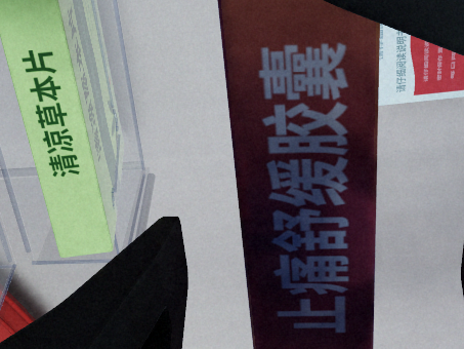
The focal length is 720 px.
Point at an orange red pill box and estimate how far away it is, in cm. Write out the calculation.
Pixel: (317, 211)
Edge pixels: (228, 108), (378, 93)
Apparent span = sqrt((378 - 228)**2 + (108 - 93)**2) = 151 px
True span ~ 2.1 cm
Distance from the camera = focal length * true span / apparent span = 720 * 2.1 / 151 = 10.0 cm
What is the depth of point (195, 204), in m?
0.37
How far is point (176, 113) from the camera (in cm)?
34.3
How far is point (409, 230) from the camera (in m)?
0.39
